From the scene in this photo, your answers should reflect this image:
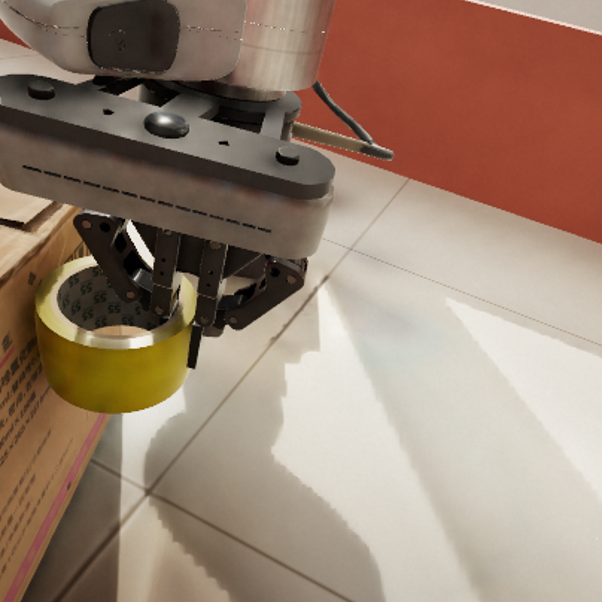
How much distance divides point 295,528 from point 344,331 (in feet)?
1.072

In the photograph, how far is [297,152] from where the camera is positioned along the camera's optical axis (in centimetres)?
17.6

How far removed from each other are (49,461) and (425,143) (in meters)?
1.152

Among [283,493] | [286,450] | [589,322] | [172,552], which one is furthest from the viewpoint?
[589,322]

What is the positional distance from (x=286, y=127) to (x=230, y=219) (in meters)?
0.080

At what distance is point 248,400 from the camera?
1.960 ft

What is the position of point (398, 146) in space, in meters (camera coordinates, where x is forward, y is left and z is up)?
(1.312, -0.250, 0.393)

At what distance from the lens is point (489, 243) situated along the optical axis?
110.1cm

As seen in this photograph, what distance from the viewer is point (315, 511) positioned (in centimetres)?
49.4

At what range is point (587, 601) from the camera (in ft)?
1.549

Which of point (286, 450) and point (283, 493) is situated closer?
point (283, 493)

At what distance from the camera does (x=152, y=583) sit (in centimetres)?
41.1

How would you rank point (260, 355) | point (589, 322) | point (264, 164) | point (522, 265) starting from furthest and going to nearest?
point (522, 265)
point (589, 322)
point (260, 355)
point (264, 164)

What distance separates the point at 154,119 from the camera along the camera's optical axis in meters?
0.170

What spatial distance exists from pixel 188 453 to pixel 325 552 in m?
0.169

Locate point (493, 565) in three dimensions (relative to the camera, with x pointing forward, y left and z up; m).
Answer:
(0.484, -0.188, -0.258)

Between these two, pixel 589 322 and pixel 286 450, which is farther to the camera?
pixel 589 322

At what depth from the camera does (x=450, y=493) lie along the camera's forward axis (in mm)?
543

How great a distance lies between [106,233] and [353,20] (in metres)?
1.151

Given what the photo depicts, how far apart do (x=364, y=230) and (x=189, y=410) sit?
1.950 ft

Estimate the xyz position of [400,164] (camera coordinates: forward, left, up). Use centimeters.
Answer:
(133.1, -25.8, 35.3)

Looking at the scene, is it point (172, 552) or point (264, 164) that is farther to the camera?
point (172, 552)

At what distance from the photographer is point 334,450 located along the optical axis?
1.840 feet
